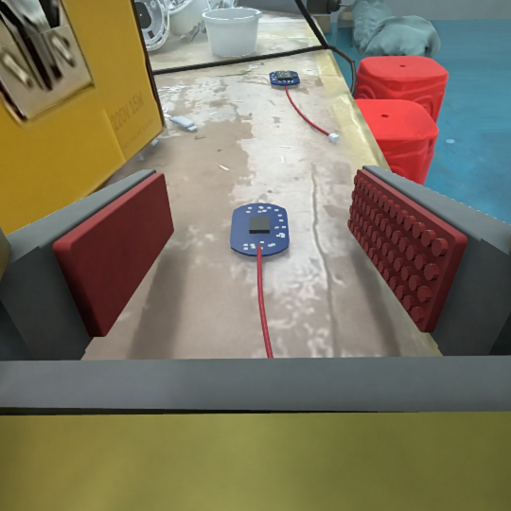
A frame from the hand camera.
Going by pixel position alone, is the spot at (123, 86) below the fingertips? No.
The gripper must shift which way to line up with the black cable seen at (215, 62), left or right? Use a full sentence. To line up with the black cable seen at (215, 62), the gripper must shift left.
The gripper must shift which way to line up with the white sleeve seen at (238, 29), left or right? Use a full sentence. To line up with the white sleeve seen at (238, 29), the gripper must shift left.
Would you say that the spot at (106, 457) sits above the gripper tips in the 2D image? No.
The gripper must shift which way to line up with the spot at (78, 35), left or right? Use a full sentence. To line up with the spot at (78, 35), the gripper must shift left.
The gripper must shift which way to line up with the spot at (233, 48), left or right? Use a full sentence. To line up with the spot at (233, 48), the gripper must shift left.
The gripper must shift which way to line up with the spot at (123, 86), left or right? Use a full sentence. To line up with the spot at (123, 86), the gripper must shift left.
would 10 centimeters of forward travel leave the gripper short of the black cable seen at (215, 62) yes
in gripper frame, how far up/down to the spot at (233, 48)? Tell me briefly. Shift 7.3 centimeters up.
